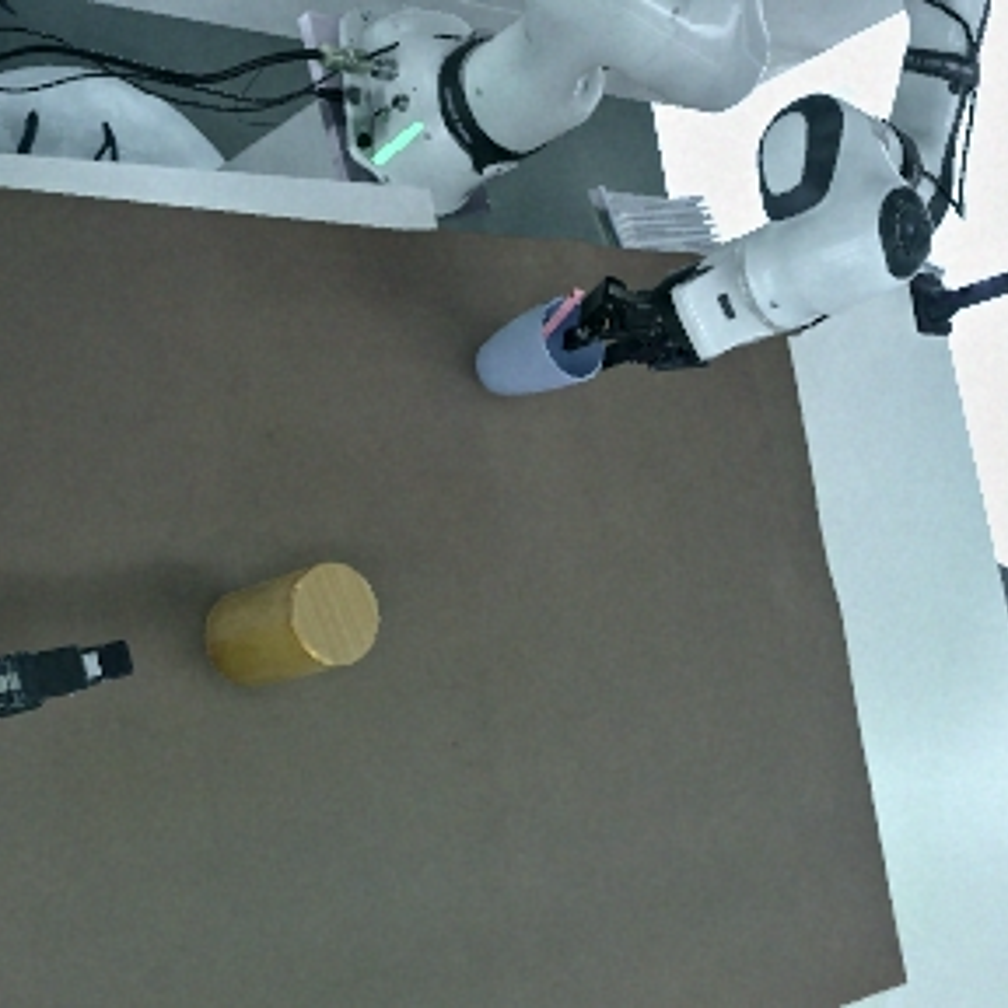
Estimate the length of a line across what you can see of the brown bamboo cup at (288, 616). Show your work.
Physical size ≈ 7.7 cm
Opposite edges: (279, 578), (303, 674)
Apparent size = √((303 − 279)² + (674 − 578)²) = 99 px
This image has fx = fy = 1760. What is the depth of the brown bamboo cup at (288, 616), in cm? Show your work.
Depth = focal length × physical size ÷ apparent size = 1760 × 7.7 ÷ 99 = 136.9 cm
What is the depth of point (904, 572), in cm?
201.5
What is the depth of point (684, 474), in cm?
180.9
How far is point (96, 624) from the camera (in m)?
1.365
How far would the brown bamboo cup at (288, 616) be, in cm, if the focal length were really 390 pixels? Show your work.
Depth = focal length × physical size ÷ apparent size = 390 × 7.7 ÷ 99 = 30.3 cm
